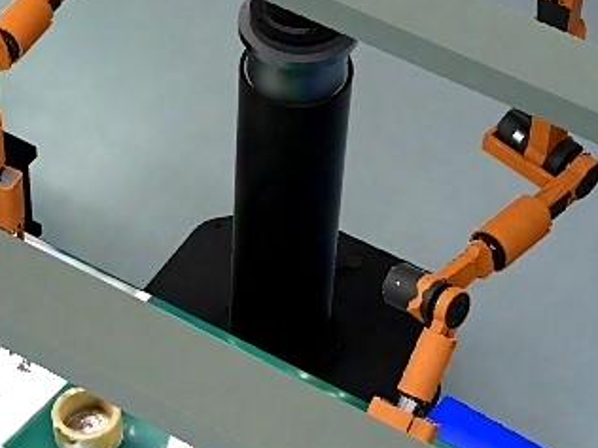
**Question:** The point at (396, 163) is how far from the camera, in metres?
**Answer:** Roughly 4.15 m.

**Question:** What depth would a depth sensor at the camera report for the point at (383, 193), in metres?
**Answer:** Its depth is about 4.09 m.

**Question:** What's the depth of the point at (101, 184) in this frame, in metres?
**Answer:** Roughly 4.07 m.

